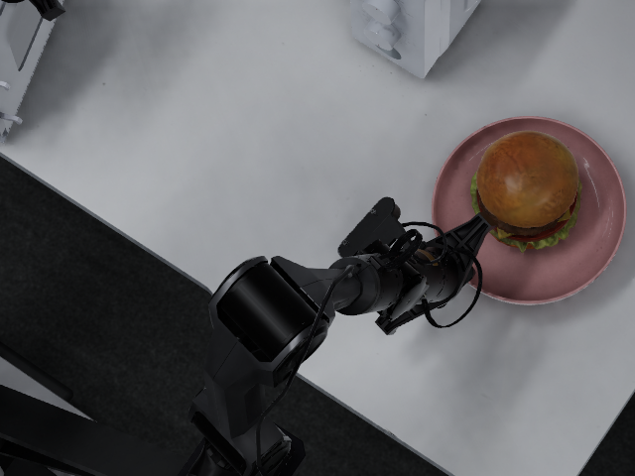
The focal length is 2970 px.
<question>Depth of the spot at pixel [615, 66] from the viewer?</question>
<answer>3.26 m</answer>
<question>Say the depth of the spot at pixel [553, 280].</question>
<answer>3.17 m</answer>
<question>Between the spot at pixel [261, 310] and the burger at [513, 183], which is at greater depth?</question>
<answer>the burger at [513, 183]</answer>
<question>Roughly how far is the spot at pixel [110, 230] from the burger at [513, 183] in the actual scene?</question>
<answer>1.03 m</answer>
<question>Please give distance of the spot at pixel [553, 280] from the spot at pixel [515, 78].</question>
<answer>0.24 m</answer>
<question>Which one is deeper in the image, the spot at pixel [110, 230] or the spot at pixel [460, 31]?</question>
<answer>the spot at pixel [110, 230]</answer>
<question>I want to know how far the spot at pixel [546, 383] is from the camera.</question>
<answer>3.16 m</answer>
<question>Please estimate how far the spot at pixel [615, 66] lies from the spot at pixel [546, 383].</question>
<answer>0.37 m</answer>
